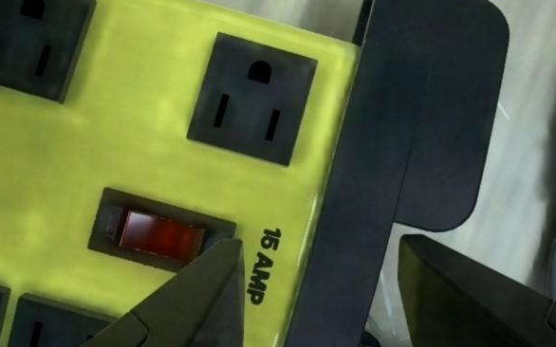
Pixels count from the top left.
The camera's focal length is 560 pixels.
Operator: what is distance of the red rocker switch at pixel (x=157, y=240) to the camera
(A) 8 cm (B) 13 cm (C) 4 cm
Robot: (B)
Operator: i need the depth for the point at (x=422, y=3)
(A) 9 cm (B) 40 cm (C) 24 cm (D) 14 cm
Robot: (D)
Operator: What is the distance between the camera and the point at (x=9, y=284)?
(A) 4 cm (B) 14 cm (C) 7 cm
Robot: (B)
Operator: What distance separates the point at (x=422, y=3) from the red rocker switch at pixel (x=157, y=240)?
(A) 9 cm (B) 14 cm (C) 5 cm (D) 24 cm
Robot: (A)
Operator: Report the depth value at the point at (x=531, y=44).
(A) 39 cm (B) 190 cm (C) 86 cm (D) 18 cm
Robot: (D)
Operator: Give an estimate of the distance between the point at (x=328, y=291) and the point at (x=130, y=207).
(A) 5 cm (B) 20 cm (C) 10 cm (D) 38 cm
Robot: (A)
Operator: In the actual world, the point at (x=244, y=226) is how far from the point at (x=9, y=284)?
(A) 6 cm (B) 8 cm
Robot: (A)
